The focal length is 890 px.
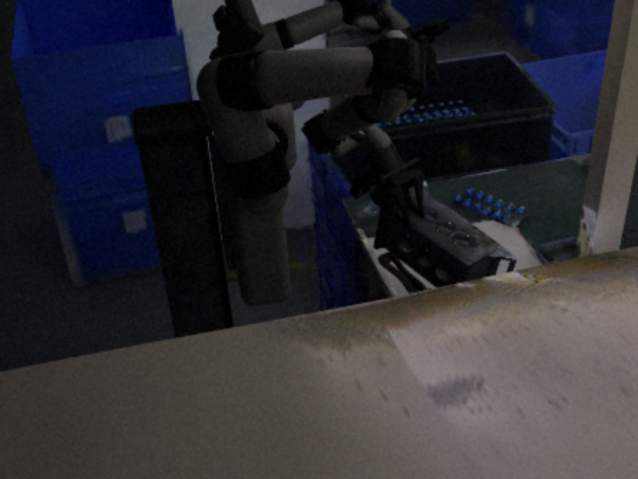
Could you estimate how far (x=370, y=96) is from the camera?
4.246 ft

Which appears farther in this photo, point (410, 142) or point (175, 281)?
point (410, 142)

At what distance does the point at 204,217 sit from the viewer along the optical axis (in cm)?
156.0

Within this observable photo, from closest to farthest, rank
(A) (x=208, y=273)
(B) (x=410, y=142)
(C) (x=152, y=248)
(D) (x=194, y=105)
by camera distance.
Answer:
(D) (x=194, y=105) < (A) (x=208, y=273) < (B) (x=410, y=142) < (C) (x=152, y=248)

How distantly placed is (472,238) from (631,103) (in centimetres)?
50.5

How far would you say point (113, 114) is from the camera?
9.217 ft

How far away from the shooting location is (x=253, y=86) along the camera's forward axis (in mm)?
1287

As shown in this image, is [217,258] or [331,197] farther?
[331,197]

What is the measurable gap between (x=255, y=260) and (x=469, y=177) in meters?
0.798

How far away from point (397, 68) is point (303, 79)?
0.136m

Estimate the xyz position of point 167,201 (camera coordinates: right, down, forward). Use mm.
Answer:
(-262, -65, 1527)

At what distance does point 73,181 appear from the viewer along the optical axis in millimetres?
2904

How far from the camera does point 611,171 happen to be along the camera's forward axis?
1.168 meters

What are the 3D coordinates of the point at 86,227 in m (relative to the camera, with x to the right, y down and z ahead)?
(-0.791, -0.042, 3.017)

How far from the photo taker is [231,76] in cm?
129.7

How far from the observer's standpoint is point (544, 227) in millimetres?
2005

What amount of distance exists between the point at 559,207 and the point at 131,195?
1.511 metres
